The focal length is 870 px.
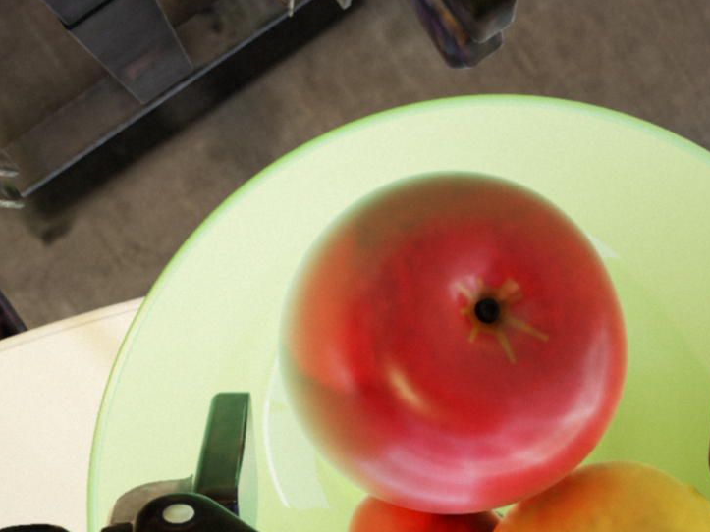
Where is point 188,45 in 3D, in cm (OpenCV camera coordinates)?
(-22.6, -29.8, 118.1)

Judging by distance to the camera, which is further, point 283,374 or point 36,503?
point 36,503

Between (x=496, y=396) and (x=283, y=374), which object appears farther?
(x=283, y=374)

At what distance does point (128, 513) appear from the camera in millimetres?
122

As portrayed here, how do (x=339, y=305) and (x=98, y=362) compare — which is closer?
(x=339, y=305)

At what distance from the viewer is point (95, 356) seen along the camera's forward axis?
0.789ft

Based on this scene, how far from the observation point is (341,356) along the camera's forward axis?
0.547 feet

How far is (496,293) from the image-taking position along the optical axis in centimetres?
17.5

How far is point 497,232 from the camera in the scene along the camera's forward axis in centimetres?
17.5

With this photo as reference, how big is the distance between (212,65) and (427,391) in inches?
43.20

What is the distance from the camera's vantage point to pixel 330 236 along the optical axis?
7.11 inches

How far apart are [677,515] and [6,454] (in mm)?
175

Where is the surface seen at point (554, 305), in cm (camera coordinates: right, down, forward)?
(3.9, 0.8, 17.3)

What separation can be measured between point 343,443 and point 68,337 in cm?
10.3

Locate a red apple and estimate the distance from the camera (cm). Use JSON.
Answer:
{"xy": [491, 298], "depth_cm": 17.3}

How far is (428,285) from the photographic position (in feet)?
0.551

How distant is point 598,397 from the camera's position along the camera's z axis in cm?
17.2

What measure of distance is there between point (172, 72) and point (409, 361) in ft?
3.342
